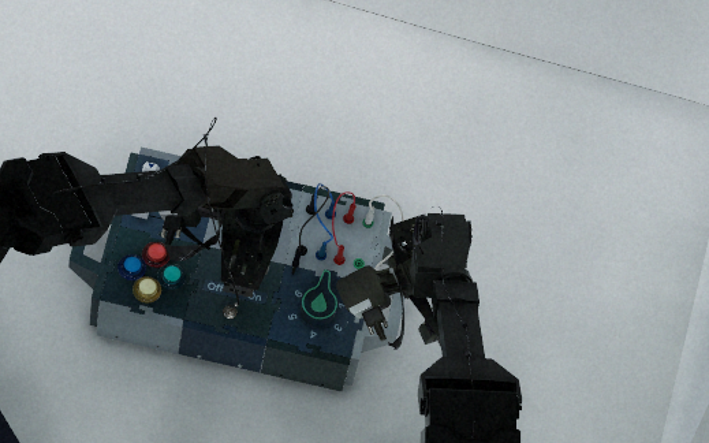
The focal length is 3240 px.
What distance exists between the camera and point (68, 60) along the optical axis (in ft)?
13.140

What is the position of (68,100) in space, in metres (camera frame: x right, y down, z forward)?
(-0.351, -0.149, 3.980)

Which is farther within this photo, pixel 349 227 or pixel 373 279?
pixel 349 227

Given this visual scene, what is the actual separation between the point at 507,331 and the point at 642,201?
255mm

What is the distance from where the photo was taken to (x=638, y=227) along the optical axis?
13.082 ft

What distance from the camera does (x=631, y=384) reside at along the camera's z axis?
3.888 meters

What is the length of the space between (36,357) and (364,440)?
399mm

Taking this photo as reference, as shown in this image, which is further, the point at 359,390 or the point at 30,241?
the point at 359,390

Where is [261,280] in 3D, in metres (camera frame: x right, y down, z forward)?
(-0.105, 0.067, 3.672)

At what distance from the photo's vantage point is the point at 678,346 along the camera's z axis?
12.856 ft

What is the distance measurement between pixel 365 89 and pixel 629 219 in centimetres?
36.5

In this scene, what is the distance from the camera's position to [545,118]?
13.267ft

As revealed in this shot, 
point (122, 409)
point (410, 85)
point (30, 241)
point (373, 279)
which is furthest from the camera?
point (410, 85)

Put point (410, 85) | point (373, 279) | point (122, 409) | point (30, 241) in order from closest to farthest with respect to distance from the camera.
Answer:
point (30, 241)
point (373, 279)
point (122, 409)
point (410, 85)

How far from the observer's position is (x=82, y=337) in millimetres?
3836

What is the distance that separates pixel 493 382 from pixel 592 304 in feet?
2.165

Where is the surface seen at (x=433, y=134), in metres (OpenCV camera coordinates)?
(0.098, -0.108, 4.015)

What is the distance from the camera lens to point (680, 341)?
392.2cm

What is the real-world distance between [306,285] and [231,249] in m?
0.155

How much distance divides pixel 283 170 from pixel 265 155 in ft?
0.097

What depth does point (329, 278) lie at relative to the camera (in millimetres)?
3793

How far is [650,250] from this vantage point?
3975 mm

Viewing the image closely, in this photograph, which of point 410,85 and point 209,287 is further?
point 410,85
